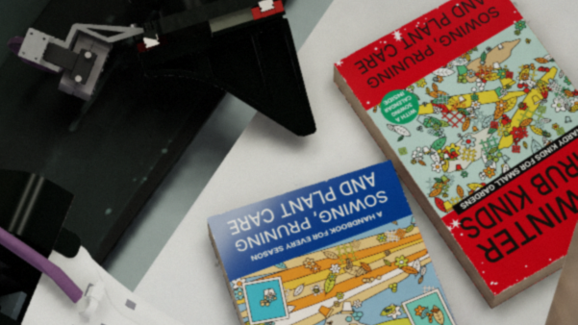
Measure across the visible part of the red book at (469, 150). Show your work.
True size ≈ 13.4 cm
Endpoints: (410, 191), (570, 81)
Apparent size = √((570 − 410)² + (191 − 81)²) = 194 px
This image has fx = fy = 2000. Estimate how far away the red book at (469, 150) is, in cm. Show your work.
Distance from the camera = focal length × true size ÷ apparent size = 2000 × 13.4 ÷ 194 = 138.1 cm
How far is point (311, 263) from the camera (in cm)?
130.6
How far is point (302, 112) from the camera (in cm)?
134.1
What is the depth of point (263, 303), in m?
1.297
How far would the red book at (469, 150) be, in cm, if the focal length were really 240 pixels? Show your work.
Distance from the camera = focal length × true size ÷ apparent size = 240 × 13.4 ÷ 194 = 16.6 cm
